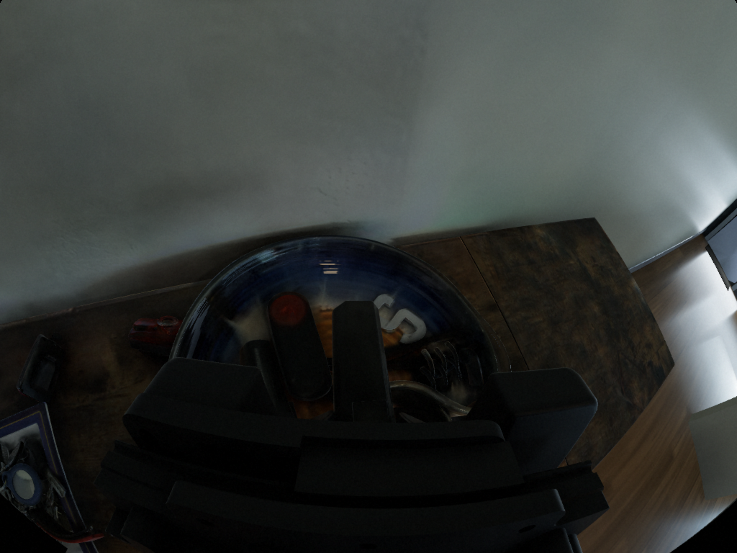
Estimate how far from the lens the white hook @ (x=406, y=338) is.
It's roughly 0.289 metres from the lens.
Depth reading at point (x=514, y=35)?
It's 0.163 metres away.
Report the depth value at point (x=232, y=140).
Maybe 0.178 metres.
Distance between point (x=82, y=220) and the white hook @ (x=406, y=338) please
Best guess: 0.296 metres.
Is the gap between the camera and point (x=82, y=220) smaller than 0.4 metres? Reply YES or NO.
YES.
the depth at point (x=602, y=202)?
Roughly 0.483 metres from the viewpoint.
